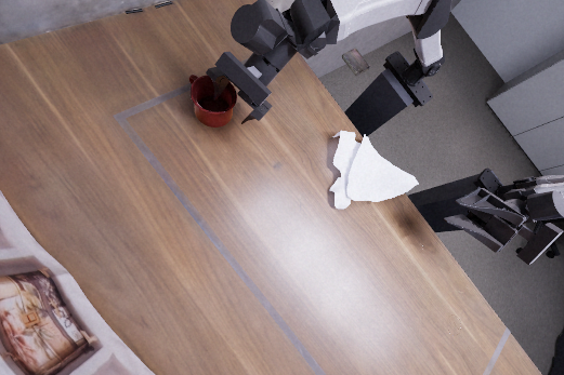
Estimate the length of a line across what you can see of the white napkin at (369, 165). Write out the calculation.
True size ~ 18.1 cm
Edge pixels: (364, 135), (377, 201)
Size in the image = sqrt((377 - 364)**2 + (201 - 135)**2) = 67 px
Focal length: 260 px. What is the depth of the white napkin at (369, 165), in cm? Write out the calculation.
Depth = focal length * true size / size in the image = 260 * 18.1 / 67 = 70.2 cm
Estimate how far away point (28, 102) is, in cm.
50.1
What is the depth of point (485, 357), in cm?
70.8
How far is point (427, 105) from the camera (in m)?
2.182
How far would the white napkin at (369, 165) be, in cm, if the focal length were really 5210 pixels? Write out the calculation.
Depth = focal length * true size / size in the image = 5210 * 18.1 / 67 = 1407.5 cm
